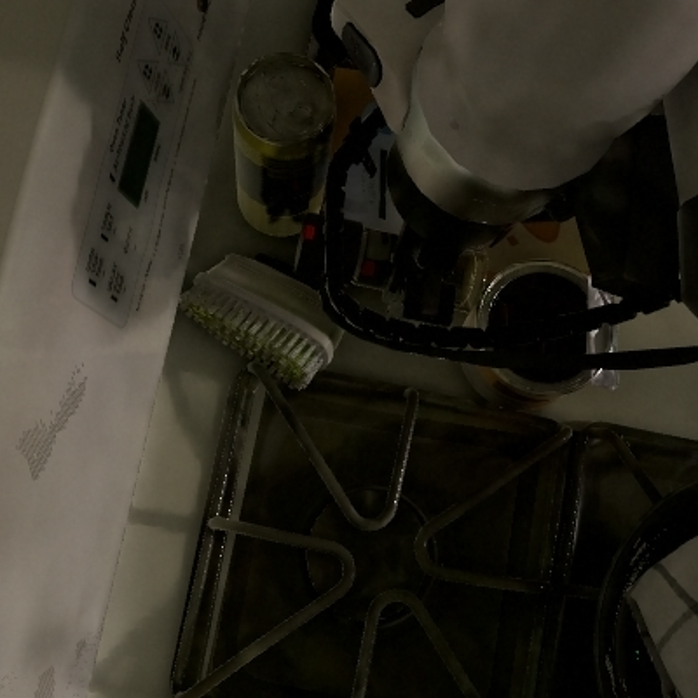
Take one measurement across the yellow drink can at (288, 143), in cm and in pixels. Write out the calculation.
Physical span ≈ 5.5 cm
Edges: (233, 143), (331, 143)
Apparent span = 331 − 233 = 98 px
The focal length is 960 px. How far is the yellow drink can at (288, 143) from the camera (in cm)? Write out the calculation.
Depth = focal length × physical span ÷ apparent span = 960 × 5.5 ÷ 98 = 53.9 cm
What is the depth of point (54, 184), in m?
0.372
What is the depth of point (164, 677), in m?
0.581
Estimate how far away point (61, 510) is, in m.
0.404
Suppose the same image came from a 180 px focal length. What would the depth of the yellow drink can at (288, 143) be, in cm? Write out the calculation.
Depth = focal length × physical span ÷ apparent span = 180 × 5.5 ÷ 98 = 10.1 cm
